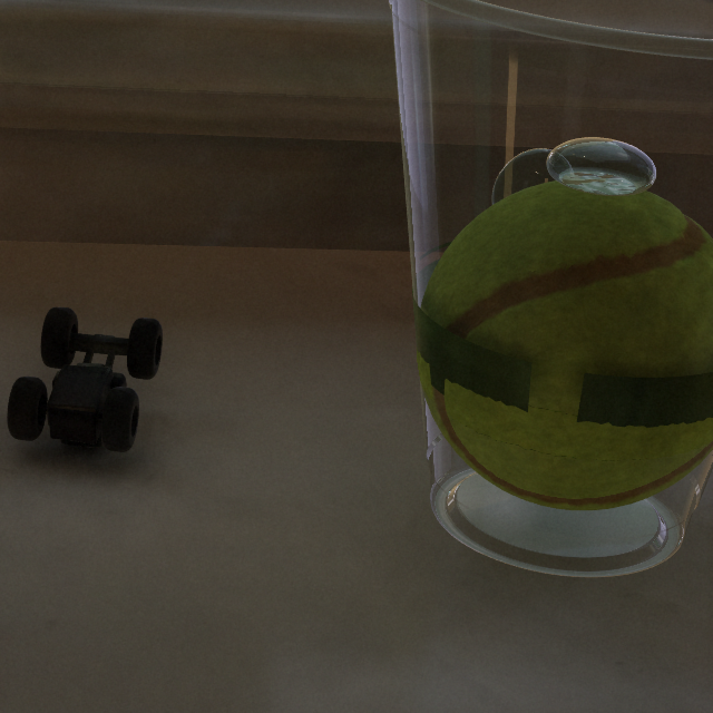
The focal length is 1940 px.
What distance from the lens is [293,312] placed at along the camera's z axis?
19.11 inches

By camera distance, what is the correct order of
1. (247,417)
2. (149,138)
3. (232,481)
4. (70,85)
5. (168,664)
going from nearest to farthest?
(168,664), (232,481), (247,417), (70,85), (149,138)

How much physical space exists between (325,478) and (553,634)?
0.07m

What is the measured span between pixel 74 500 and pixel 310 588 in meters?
0.05

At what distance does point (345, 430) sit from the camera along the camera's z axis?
1.390ft

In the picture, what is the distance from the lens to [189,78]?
0.46 m

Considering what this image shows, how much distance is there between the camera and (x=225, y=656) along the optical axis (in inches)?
13.12

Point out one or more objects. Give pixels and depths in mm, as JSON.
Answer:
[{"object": "small black toy", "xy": [96, 401], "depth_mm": 393}, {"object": "green ball", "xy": [656, 442], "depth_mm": 355}]

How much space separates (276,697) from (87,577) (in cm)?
5.0

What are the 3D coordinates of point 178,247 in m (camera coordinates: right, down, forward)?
(-0.048, -0.029, 0.521)

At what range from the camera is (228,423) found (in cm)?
42.1

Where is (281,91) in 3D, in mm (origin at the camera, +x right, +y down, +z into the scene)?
(-18, -64, 467)

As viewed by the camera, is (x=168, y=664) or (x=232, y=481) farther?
(x=232, y=481)

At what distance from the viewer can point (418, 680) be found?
0.33 meters

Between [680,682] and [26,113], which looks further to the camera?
[26,113]

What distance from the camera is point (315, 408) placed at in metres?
0.43

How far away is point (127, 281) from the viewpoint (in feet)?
1.62

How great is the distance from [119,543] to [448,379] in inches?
2.73
